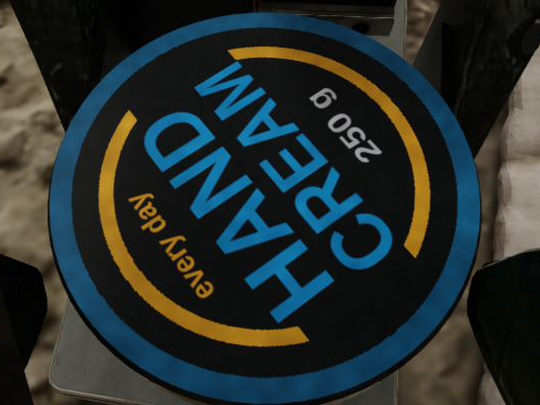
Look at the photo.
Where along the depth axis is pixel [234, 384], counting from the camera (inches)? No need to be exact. 4 inches
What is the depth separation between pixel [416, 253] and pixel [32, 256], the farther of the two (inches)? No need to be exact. 4 inches
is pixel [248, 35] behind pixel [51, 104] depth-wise no
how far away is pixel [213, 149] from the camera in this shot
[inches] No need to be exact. 5 inches
